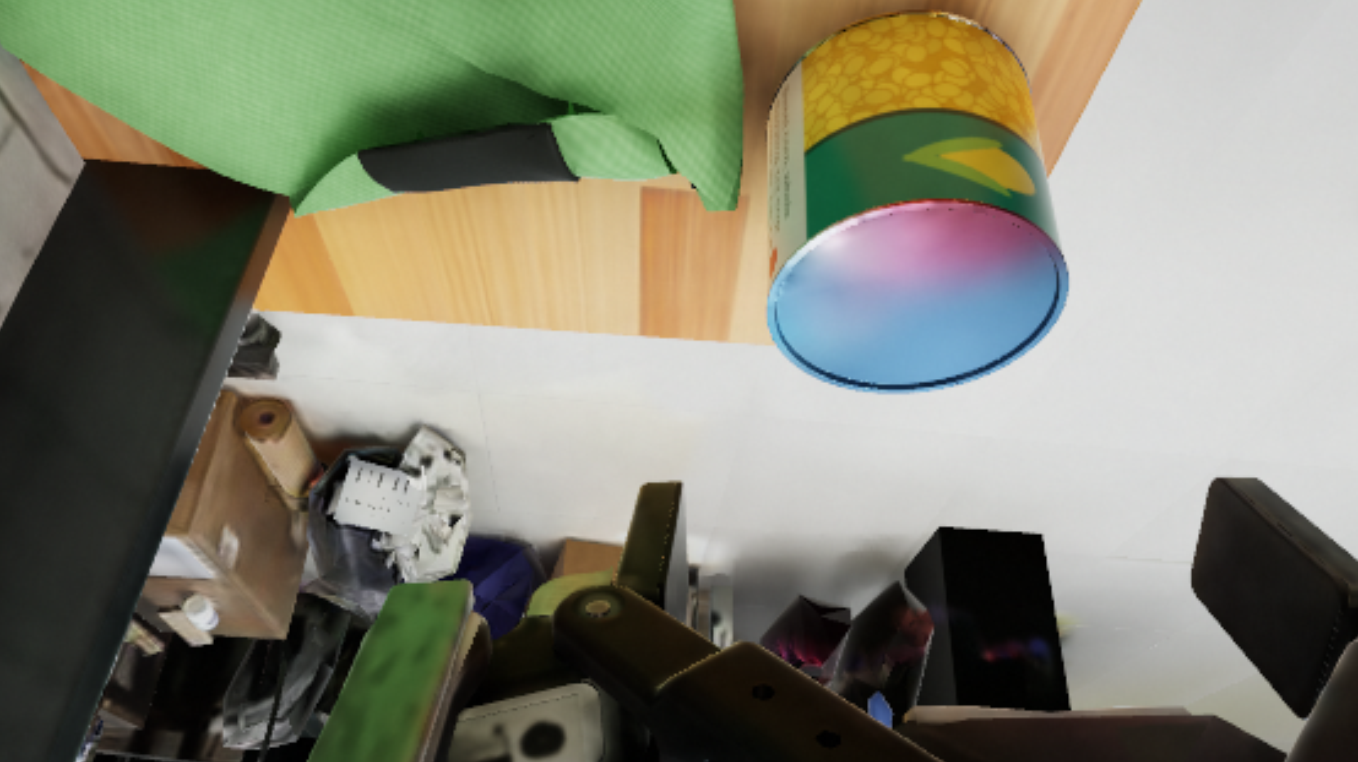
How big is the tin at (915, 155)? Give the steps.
True size ~ 8.4 cm
Opposite edges: (914, 10), (919, 391)
Size in the image = sqrt((919 - 914)**2 + (391 - 10)**2) = 381 px
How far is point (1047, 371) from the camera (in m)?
1.300
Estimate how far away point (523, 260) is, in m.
0.271
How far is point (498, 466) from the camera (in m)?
1.559
